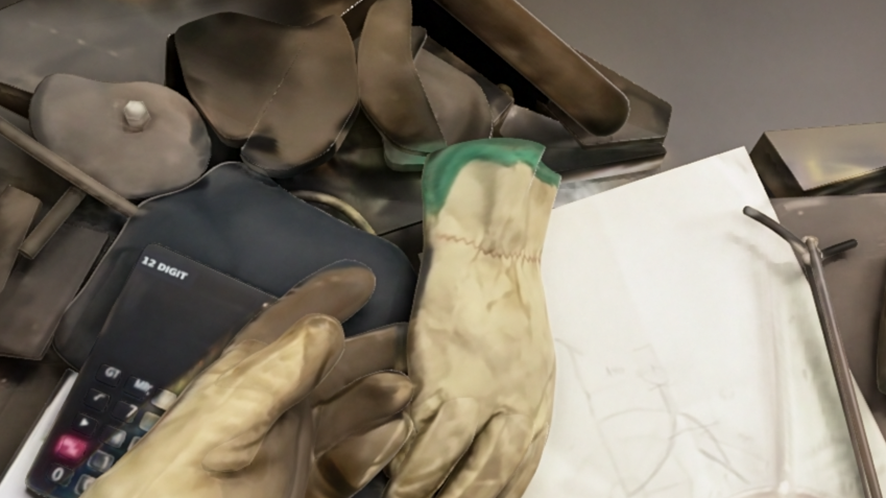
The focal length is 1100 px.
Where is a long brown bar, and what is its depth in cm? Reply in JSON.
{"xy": [558, 75], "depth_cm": 70.1}
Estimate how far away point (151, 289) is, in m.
0.609
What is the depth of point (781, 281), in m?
0.704
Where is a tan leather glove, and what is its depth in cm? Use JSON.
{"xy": [468, 190], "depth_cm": 61.2}
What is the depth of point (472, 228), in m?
0.614
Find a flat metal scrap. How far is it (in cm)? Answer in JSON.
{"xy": [32, 304], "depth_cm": 63.3}
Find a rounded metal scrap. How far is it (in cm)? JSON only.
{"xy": [129, 164], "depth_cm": 65.0}
